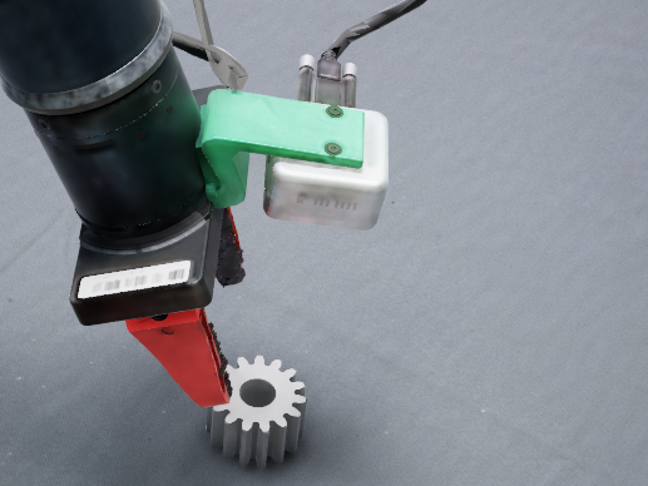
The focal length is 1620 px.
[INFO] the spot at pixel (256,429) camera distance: 27.0 inches.
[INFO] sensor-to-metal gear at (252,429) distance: 27.0 inches.
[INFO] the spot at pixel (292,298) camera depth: 30.2 inches.
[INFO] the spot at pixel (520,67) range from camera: 35.5 inches.
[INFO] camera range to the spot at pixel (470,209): 32.3 inches.
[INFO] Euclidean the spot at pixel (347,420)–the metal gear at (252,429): 2.1 inches.
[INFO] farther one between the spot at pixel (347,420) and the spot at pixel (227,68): The spot at pixel (347,420).
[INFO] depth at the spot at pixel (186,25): 35.5 inches.
